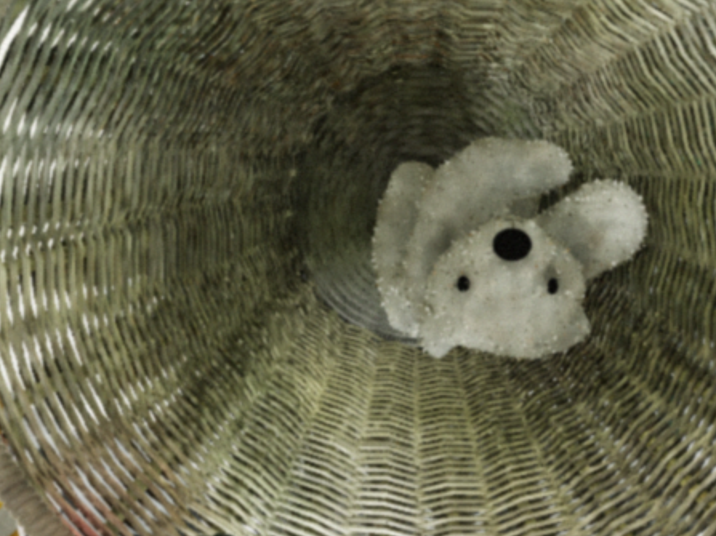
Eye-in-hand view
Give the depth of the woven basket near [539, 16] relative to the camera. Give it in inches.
8.9

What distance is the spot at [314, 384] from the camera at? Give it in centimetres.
32.9

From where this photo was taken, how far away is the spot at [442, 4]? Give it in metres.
0.252

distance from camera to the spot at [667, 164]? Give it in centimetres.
22.2

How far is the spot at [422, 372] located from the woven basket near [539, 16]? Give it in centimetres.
23.1

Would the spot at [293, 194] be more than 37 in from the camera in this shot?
no

